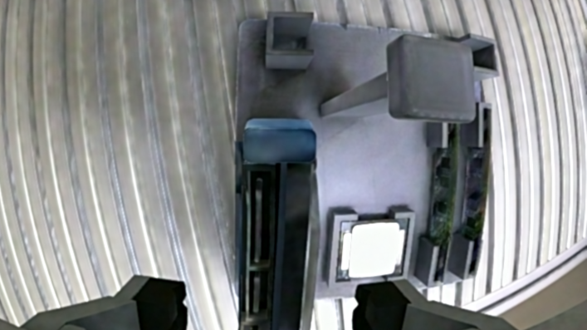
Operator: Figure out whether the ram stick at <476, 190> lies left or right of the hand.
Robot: right
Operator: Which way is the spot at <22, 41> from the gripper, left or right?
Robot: left
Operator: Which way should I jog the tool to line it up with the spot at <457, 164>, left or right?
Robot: right
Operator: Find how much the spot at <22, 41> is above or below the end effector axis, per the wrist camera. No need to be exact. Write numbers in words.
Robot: up fourteen centimetres
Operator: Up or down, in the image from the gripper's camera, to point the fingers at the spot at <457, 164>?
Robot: up
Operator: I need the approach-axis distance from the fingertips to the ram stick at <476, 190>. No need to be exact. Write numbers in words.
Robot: thirteen centimetres
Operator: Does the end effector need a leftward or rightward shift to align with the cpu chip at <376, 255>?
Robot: right
